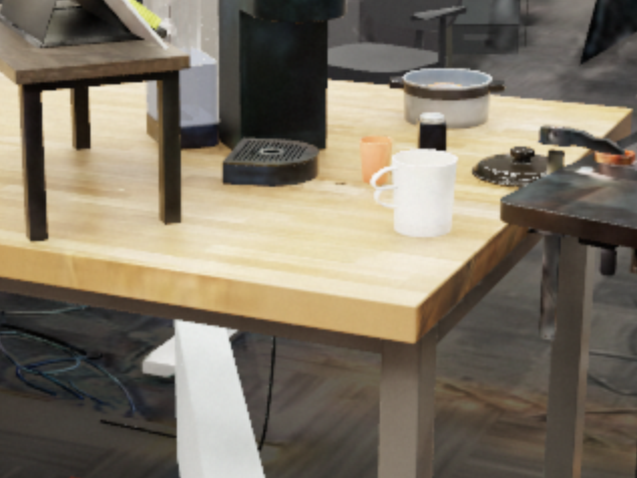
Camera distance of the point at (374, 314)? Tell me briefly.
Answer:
Roughly 1.69 m from the viewpoint.
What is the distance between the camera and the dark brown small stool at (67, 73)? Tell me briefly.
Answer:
1.80 m, roughly.
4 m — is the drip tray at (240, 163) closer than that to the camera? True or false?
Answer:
True.
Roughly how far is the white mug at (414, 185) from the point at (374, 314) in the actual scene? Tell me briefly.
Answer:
I'd say 0.22 m.
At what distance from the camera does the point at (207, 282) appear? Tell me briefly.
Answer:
Its depth is about 1.75 m.
